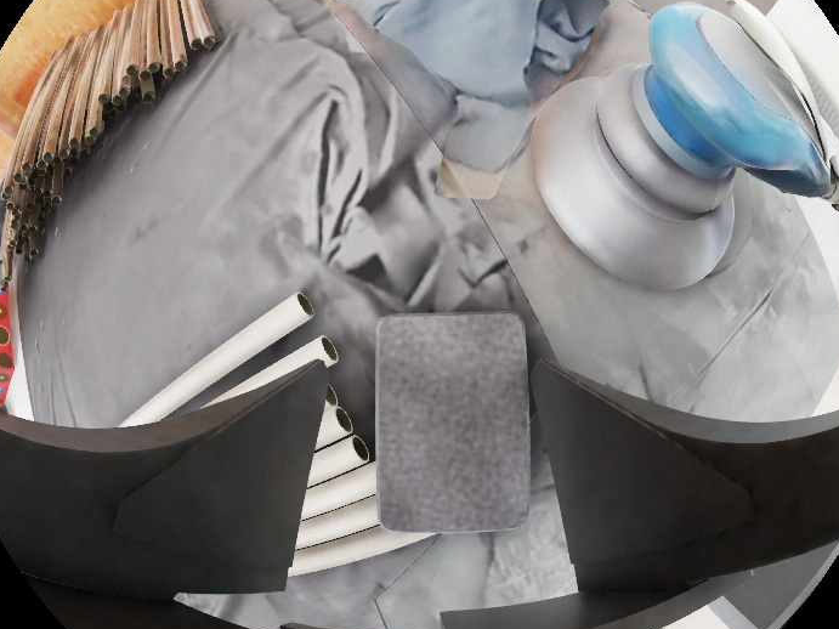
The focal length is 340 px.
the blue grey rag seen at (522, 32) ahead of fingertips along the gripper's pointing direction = 5.4 inches
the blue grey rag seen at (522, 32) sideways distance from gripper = 2.0 inches right
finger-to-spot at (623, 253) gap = 3.7 inches
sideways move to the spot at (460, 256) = 0.5 inches right
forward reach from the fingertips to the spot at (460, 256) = 1.9 inches
